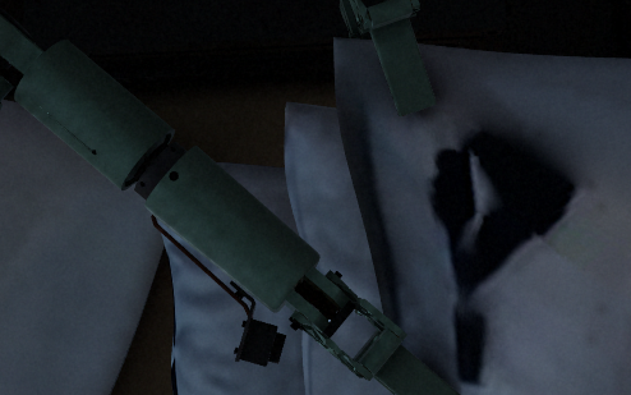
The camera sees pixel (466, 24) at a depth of 139 centimeters.
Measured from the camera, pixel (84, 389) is 135 centimeters away.
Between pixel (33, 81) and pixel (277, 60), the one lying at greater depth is pixel (277, 60).
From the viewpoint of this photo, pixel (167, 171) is 70 centimeters away.
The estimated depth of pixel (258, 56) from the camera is 150 centimeters.
